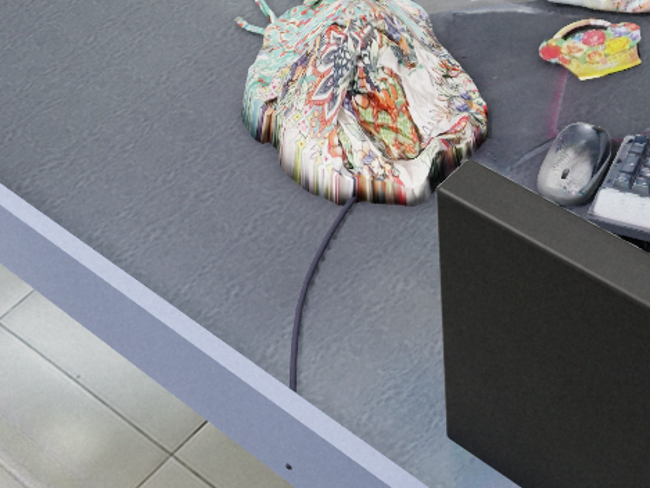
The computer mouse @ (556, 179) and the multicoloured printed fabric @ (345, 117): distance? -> ~23 cm
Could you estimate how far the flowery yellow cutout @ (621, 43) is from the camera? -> ~150 cm
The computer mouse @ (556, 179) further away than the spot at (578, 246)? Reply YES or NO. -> YES
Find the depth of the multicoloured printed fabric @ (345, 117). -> ~140 cm
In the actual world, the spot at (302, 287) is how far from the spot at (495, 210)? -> ~52 cm
